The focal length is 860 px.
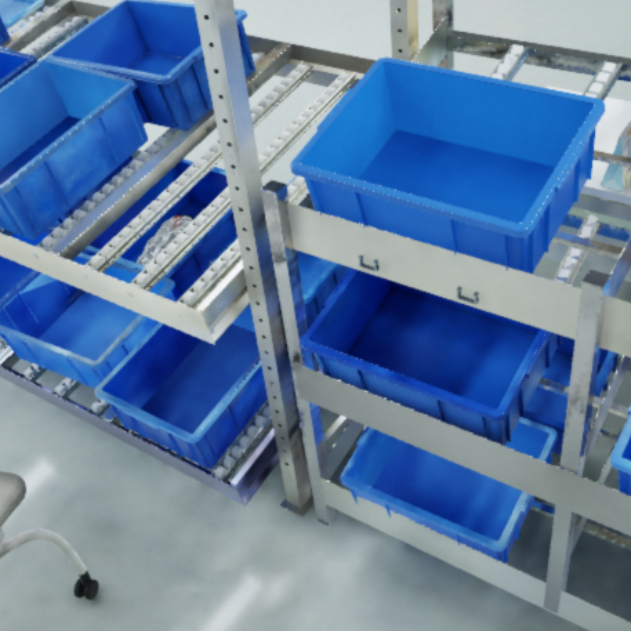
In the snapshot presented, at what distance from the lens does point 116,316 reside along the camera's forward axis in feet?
8.873

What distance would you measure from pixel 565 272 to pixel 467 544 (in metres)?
0.691

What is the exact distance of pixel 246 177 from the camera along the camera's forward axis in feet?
5.706

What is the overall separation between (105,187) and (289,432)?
79.7 centimetres

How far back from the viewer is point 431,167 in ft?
5.782

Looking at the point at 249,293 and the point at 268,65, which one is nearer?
the point at 249,293

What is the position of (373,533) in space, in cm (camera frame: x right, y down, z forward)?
(15.7, 59.1, 230.8)

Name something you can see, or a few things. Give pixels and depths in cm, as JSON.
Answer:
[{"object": "crate", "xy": [10, 133], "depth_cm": 239.3}]

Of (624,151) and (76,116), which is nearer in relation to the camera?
(624,151)

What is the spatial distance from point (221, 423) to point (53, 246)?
0.602m

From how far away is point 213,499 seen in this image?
2.459 meters

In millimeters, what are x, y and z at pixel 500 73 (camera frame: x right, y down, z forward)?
(417, -544, 1926)

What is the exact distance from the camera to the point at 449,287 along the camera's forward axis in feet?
5.197

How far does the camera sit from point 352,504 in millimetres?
2196

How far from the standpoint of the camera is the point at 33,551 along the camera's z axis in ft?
7.820

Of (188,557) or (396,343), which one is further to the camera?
(188,557)

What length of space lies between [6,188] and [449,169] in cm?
102.7

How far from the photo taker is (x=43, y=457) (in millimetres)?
2655
